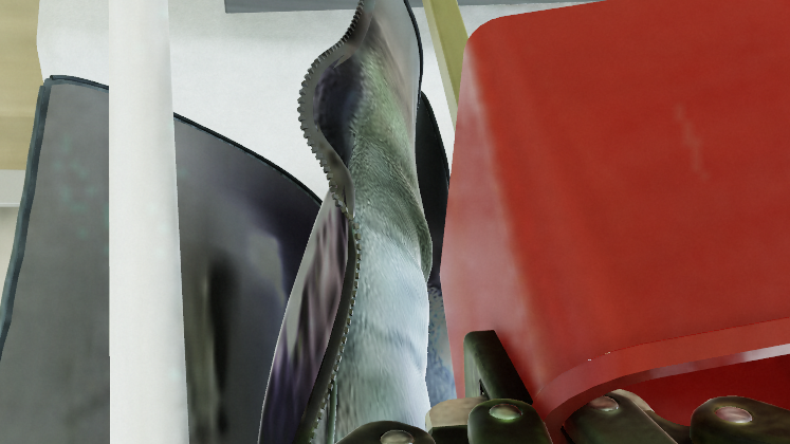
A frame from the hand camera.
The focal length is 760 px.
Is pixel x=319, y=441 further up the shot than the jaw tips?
No.
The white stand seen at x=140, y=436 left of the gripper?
Yes.
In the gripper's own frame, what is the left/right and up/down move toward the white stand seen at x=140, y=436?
130 mm to the left, then 116 mm down.
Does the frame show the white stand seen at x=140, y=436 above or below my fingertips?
Below.
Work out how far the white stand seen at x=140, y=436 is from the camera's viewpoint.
374 mm.
